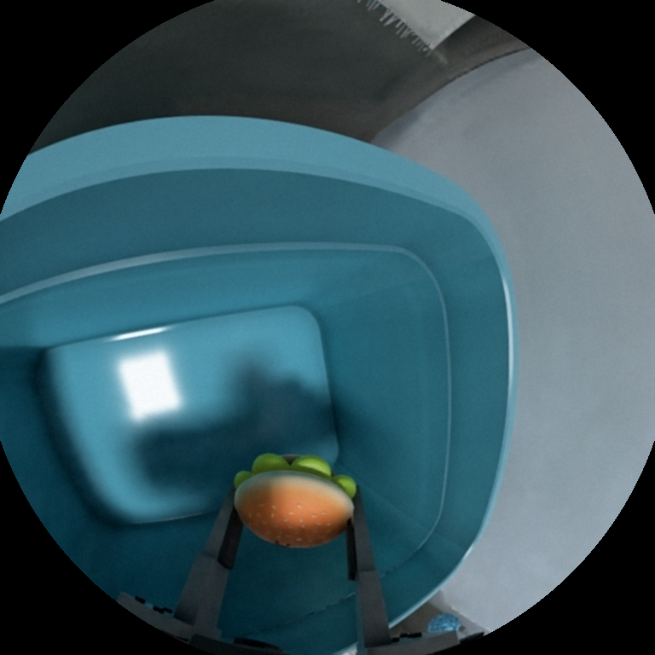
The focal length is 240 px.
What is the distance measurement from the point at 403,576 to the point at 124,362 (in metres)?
0.218

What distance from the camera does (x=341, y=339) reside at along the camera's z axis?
6.54 inches

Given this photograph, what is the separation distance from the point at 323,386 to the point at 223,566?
14.8cm

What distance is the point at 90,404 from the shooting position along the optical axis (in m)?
0.100

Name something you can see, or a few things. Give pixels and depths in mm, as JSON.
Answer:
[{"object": "orange toy hamburger", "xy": [319, 512], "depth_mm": 73}]

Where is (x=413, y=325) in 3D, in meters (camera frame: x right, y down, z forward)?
(0.041, -0.001, 0.110)

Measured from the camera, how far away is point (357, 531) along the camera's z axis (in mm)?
72

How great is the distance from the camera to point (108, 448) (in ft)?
0.337

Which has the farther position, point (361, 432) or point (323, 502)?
point (361, 432)

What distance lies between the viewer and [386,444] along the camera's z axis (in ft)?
0.458

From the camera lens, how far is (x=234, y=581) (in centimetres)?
7.6

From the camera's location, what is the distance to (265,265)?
0.232 feet

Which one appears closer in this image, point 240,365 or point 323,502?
point 323,502

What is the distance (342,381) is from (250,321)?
8.0 cm

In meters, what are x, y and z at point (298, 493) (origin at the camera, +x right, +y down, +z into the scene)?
(-0.011, 0.062, 0.074)

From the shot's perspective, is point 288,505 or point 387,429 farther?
point 387,429

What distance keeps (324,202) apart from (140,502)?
0.741 ft

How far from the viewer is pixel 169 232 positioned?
3.7 centimetres
